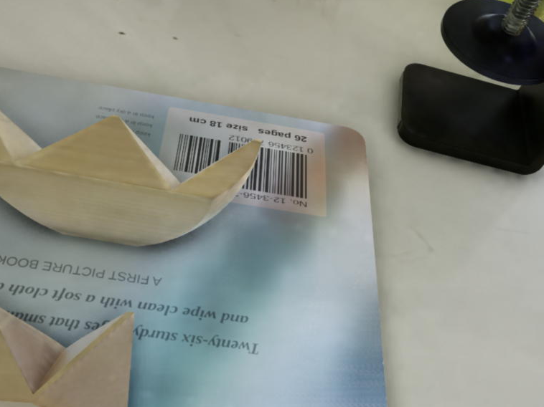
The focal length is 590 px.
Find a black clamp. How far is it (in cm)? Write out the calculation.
Location: (443, 98)
Endpoints: (507, 2), (507, 171)
Span in the image = 171 - 2 = 169 px
Real span ≈ 6.0 cm
Depth = focal length × real span / span in the image = 590 × 6.0 / 169 = 20.9 cm
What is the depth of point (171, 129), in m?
0.18
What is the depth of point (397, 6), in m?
0.28
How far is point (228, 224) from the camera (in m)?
0.17
